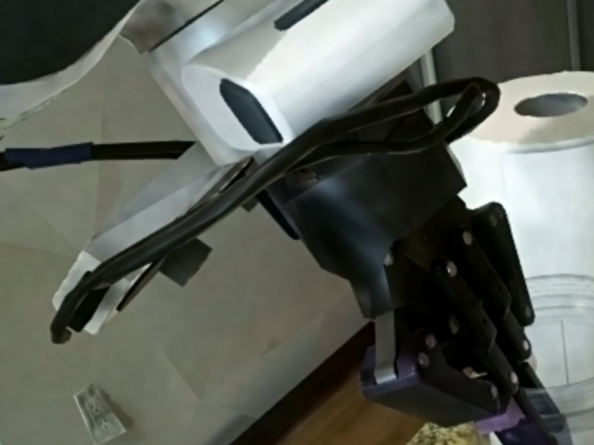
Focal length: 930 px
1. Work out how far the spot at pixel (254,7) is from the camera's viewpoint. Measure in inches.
12.3 inches
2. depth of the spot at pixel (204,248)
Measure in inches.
15.1 inches
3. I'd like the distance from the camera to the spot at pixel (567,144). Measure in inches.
20.9 inches
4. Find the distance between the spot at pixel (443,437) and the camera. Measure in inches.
29.7 inches
